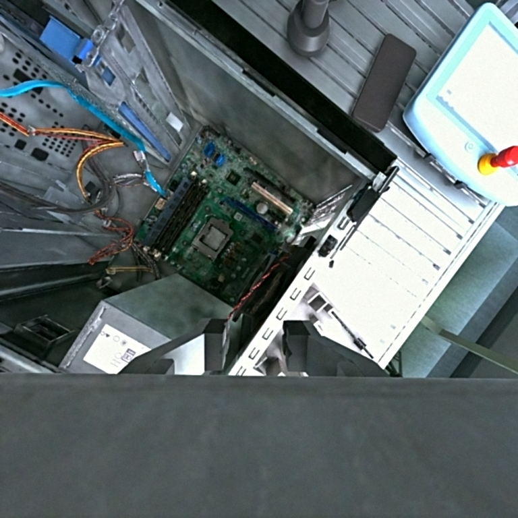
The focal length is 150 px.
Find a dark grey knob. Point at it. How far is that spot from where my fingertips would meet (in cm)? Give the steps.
Where the fingertips would meet: at (255, 331), depth ≈ 8.8 cm
Dark grey knob: at (306, 17), depth ≈ 24.6 cm
Forward = object depth - fingertip depth = 24.6 - 8.8 = 15.8 cm
Right of the fingertips ≈ 7.8 cm
Down from the fingertips ≈ -42.9 cm
Distance = √(forward² + right² + down²) = √(15.8² + 7.8² + (-42.9)²) = 46.4 cm
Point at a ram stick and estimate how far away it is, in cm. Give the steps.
Pixel: (181, 191)
Opposite edges: (145, 246), (188, 179)
Span in the image = √((188 - 145)² + (246 - 179)²) = 80 px
Physical span ≈ 13.2 cm
Distance from the camera = focal length × physical span / span in the image = 150 × 13.2 / 80 = 24.8 cm
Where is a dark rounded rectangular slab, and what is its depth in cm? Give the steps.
Pixel: (371, 113)
Opposite edges: (367, 76), (400, 90)
Span in the image = √((400 - 367)² + (90 - 76)²) = 36 px
Physical span ≈ 7.0 cm
Distance from the camera = focal length × physical span / span in the image = 150 × 7.0 / 36 = 29.2 cm
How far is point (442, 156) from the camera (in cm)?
27.4
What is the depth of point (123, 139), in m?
0.268
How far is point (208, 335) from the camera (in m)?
0.068
